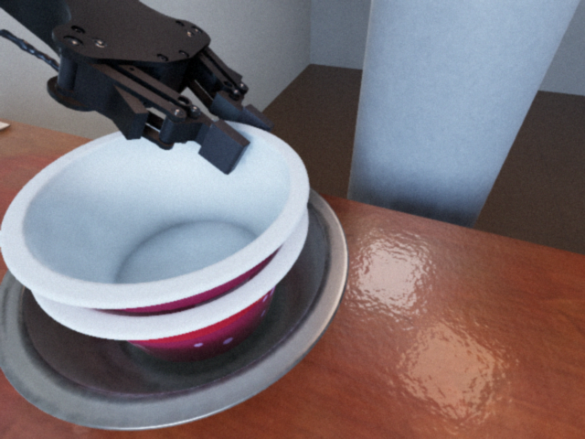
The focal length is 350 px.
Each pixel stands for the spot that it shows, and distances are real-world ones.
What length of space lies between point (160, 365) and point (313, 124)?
6.248 feet

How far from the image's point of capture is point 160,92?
144 mm

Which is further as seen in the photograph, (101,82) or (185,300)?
(101,82)

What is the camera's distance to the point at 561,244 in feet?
4.123

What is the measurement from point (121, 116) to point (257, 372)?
109 millimetres

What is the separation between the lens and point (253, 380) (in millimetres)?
115

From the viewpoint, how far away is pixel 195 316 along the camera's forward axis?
0.364ft

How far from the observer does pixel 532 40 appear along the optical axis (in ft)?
0.869

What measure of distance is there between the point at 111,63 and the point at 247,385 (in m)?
0.130

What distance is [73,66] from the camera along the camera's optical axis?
0.432 ft

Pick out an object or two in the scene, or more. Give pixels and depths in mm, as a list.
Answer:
- plastic bowl (213,331): 132 mm

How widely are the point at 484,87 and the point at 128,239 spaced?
11.45 inches

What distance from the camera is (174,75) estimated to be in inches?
6.56

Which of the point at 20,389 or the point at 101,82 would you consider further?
the point at 101,82

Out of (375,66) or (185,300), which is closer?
(185,300)

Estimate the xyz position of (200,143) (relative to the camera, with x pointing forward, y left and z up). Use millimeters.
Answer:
(158, 42, 35)

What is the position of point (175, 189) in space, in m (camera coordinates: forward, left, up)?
(0.188, 0.063, 0.016)

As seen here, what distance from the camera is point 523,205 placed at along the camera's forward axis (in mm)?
1422
